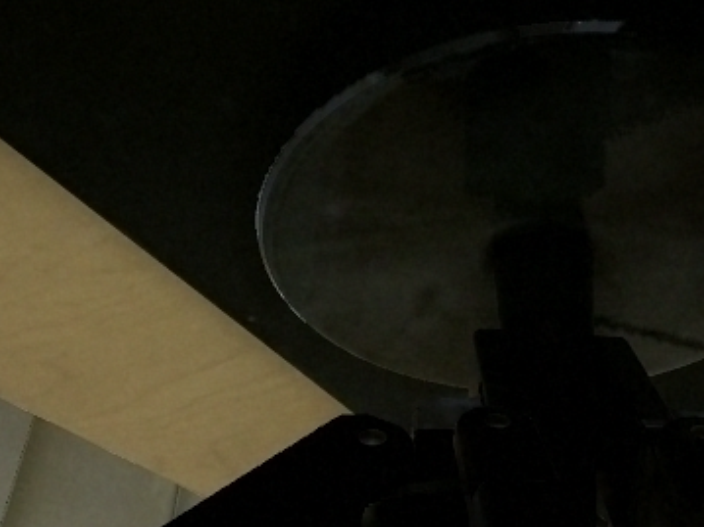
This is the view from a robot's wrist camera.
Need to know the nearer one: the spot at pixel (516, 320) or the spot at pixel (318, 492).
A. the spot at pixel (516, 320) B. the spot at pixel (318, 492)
B. the spot at pixel (318, 492)
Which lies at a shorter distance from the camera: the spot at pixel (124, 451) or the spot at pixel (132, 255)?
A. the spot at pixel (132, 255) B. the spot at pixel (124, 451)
A. the spot at pixel (132, 255)
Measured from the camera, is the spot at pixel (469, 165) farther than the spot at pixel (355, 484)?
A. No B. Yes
B. Yes
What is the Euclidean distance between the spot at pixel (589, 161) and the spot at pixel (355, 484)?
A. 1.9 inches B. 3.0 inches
B. 3.0 inches
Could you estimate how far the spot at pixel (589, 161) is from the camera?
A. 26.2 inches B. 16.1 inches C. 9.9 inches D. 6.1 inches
D. 6.1 inches
